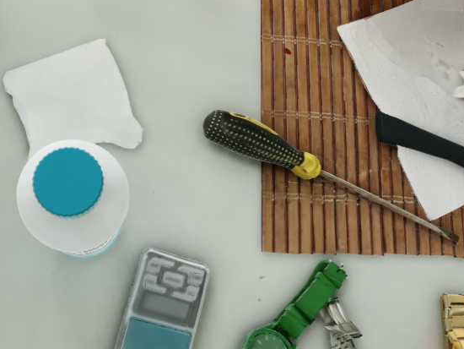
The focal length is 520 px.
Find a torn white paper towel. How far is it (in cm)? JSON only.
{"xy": [88, 94], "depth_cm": 49.3}
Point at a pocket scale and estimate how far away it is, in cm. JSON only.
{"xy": [175, 308], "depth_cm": 44.6}
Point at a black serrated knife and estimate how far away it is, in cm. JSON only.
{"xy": [403, 133], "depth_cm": 51.6}
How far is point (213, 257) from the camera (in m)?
0.480
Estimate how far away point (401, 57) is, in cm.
54.8
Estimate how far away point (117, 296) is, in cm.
46.0
